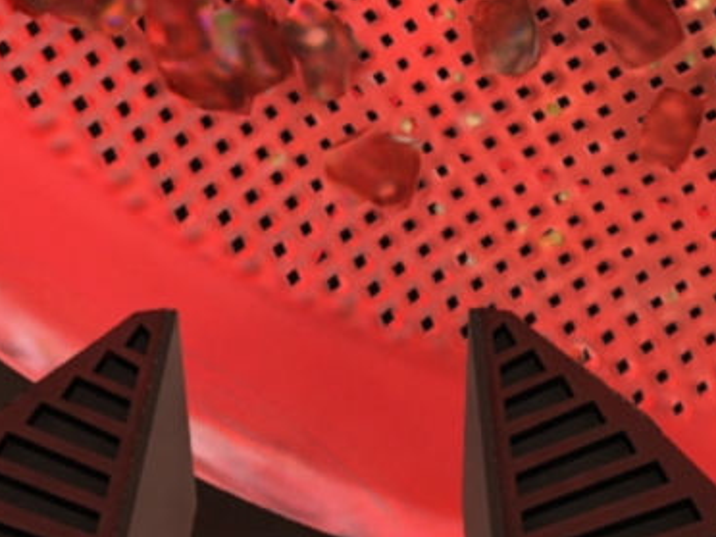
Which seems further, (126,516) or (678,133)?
(678,133)

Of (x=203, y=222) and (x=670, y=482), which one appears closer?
(x=670, y=482)

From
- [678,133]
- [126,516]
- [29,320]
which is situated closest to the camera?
[126,516]

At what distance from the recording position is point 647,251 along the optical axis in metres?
0.31

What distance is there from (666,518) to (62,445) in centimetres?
5.4

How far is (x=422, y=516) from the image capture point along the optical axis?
271 millimetres

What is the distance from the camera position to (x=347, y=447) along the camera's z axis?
28.0 centimetres

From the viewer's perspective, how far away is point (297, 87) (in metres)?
0.31

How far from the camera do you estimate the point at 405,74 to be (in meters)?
0.30

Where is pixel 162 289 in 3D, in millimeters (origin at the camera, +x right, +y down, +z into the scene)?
(-38, 4, 291)

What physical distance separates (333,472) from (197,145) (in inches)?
3.13

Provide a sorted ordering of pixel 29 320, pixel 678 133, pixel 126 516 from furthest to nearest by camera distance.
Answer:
pixel 678 133
pixel 29 320
pixel 126 516

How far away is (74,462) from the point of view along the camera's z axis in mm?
133

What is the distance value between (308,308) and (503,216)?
0.05m

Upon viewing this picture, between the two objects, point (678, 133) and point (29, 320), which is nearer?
point (29, 320)

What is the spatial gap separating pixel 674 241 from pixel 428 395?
62 millimetres

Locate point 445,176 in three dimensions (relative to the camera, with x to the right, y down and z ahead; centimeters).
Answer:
(1.9, -2.0, 31.2)

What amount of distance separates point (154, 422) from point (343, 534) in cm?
14.4

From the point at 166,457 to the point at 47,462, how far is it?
1.4cm

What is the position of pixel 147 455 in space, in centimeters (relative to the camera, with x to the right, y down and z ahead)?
(-1.9, 1.7, 13.4)

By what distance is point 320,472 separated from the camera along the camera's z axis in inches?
10.71

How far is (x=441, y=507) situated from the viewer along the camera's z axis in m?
0.27

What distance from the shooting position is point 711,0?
28.4 cm
